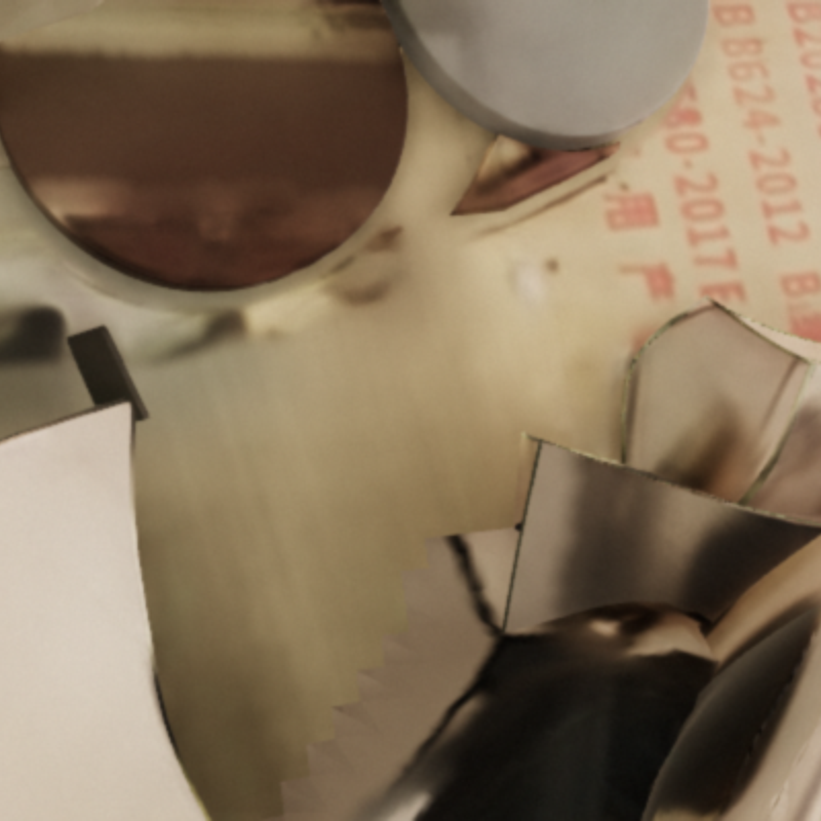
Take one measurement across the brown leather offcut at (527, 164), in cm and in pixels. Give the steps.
Physical span ≈ 3.0 cm
Endpoints: (515, 139), (541, 192)
Span in the image = √((541 - 515)² + (192 - 139)²) = 59 px
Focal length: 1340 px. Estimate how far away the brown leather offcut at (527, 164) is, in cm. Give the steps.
Depth = focal length × physical span / span in the image = 1340 × 3.0 / 59 = 68.1 cm
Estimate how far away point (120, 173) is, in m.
0.61
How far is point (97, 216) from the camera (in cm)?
60.0
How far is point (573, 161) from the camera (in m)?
0.69
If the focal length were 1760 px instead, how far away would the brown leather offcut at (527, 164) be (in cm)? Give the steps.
Depth = focal length × physical span / span in the image = 1760 × 3.0 / 59 = 89.5 cm
